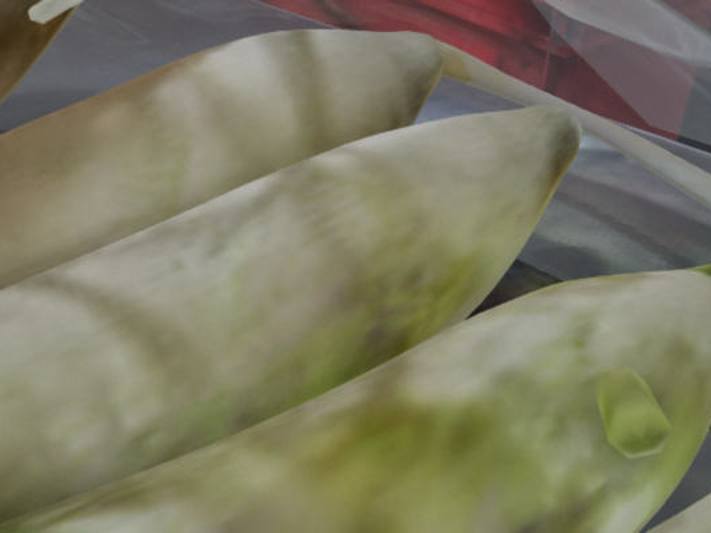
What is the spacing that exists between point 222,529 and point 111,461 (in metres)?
0.02

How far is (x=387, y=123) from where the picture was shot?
176 millimetres

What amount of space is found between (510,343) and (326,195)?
0.130 feet

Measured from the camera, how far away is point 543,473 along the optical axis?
9.3 cm

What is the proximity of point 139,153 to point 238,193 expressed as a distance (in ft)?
0.09

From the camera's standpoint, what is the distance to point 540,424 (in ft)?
0.31

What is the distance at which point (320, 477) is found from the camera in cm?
8.8

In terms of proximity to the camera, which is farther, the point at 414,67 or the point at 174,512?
the point at 414,67

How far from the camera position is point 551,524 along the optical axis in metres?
0.09

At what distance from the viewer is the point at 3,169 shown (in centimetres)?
13.4

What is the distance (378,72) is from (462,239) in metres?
0.06

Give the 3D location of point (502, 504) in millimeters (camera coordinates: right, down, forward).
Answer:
(18, 29, 90)

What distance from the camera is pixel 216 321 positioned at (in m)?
0.11

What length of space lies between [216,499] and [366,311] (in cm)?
4.1

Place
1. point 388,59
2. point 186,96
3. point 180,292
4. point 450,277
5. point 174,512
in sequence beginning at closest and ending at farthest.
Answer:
point 174,512 < point 180,292 < point 450,277 < point 186,96 < point 388,59

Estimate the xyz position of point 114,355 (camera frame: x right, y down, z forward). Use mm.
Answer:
(-33, 12, 100)

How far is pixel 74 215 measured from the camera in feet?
0.44

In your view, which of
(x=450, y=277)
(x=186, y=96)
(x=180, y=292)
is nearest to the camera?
(x=180, y=292)

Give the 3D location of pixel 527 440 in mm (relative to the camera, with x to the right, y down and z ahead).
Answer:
(22, 22, 94)

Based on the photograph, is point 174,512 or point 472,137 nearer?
point 174,512

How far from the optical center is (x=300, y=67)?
163 millimetres

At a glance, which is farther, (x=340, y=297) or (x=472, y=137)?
(x=472, y=137)

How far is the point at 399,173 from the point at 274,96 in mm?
43
